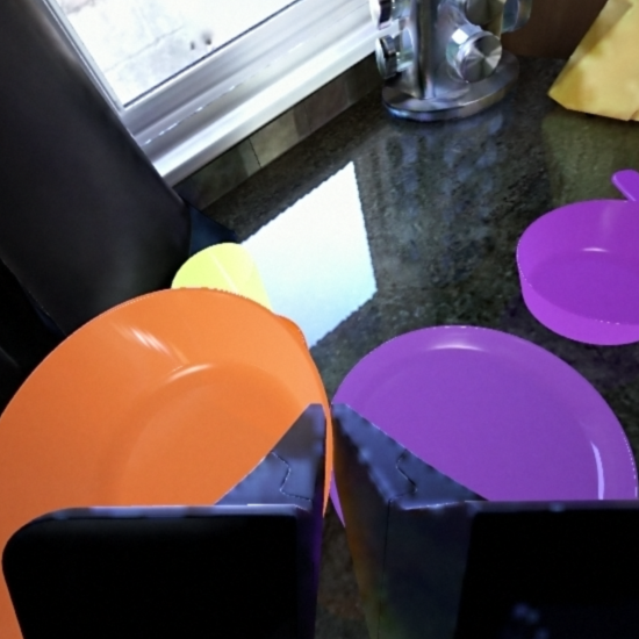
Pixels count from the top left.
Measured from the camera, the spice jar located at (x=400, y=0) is 44.7 cm away.
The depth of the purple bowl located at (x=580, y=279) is 31.4 cm.
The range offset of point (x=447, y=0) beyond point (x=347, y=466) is 34.6 cm.
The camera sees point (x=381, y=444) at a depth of 7.8 cm.
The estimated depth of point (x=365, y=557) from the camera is 7.1 cm.
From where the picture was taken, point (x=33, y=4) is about 25.3 cm away.
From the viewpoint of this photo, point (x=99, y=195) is 30.5 cm away.
